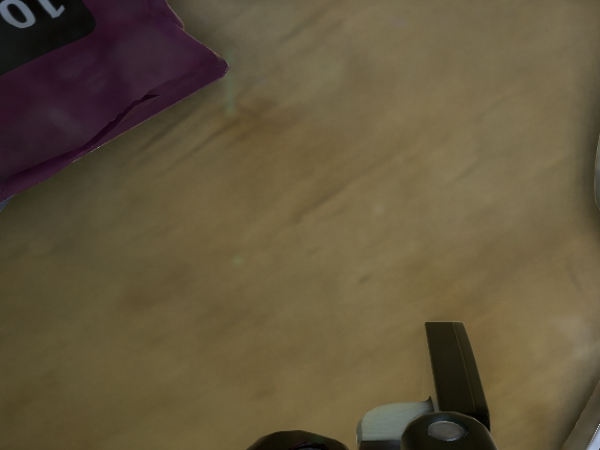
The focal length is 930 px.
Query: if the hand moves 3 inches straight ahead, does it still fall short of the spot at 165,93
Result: no
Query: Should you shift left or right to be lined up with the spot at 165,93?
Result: left
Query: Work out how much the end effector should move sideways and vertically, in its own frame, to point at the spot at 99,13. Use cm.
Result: left 7.9 centimeters; up 6.2 centimeters
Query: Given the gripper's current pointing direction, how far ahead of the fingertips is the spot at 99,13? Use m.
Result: approximately 0.025 meters
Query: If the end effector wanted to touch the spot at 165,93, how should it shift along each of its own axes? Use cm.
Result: left 7.1 centimeters; up 4.5 centimeters; forward 3.6 centimeters
